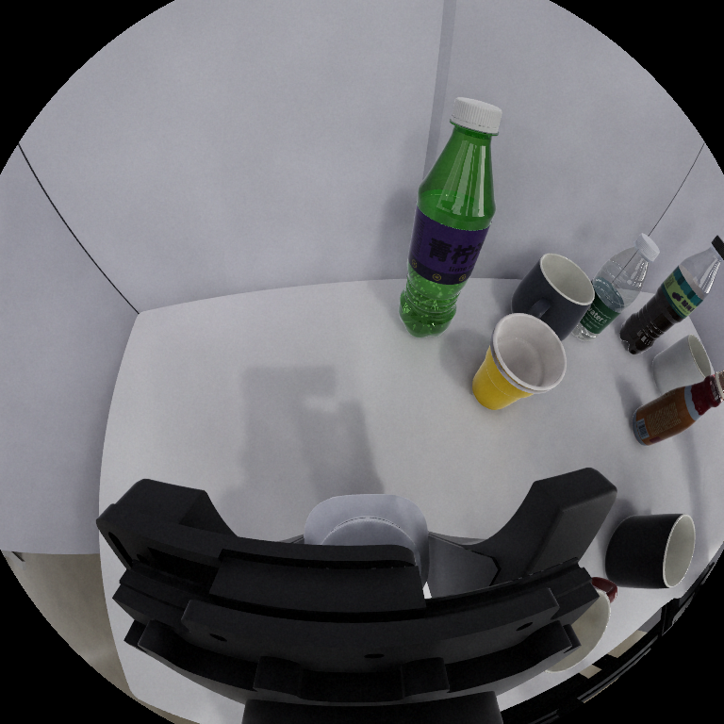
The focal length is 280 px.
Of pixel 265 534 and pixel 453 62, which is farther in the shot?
pixel 265 534

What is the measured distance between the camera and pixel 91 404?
26.5 centimetres

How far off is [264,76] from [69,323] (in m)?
0.354

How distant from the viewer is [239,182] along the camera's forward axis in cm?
21.1

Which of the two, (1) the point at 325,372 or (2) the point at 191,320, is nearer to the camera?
(1) the point at 325,372

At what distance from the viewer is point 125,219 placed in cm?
20.5

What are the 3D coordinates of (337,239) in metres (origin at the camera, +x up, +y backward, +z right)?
(0.136, -0.292, -0.028)

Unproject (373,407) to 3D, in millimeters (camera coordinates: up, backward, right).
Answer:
(-45, -276, 12)

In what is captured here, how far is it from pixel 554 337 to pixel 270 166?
0.301m

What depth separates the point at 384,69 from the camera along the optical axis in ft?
0.427

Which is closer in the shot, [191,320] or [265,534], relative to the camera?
[265,534]

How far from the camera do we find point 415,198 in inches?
9.79

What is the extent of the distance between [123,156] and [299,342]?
0.285 m

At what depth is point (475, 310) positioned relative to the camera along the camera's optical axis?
33.3cm

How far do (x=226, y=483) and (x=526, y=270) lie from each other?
46.5cm

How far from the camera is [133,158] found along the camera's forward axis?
5.93 inches

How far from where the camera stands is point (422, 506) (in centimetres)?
23.1
